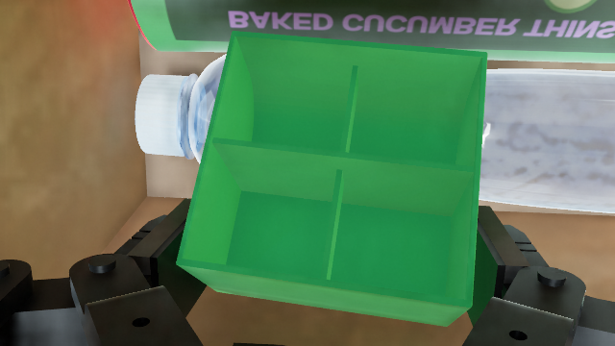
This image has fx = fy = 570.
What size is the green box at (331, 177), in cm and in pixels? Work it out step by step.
Physical size: about 6.4 cm
Edges: (199, 166), (479, 190)
Apparent size = sqrt((479 - 199)^2 + (190 - 166)^2) = 281 px
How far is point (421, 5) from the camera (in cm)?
18.8
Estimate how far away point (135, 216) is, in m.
0.27
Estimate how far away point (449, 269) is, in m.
0.15
